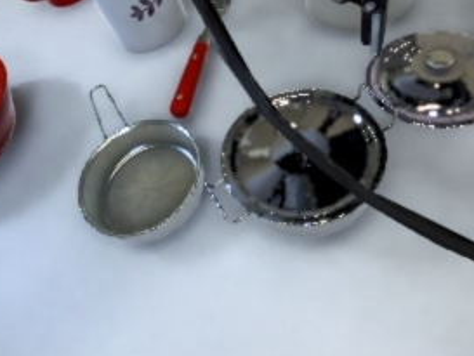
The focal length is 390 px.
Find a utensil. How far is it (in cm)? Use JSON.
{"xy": [181, 92], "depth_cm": 33.9}
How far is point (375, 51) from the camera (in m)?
0.263
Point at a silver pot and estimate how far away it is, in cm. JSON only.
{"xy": [309, 230], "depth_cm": 23.0}
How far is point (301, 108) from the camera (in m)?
0.261
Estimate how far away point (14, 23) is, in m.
0.542
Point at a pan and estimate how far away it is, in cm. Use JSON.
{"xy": [143, 190], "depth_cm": 30.8}
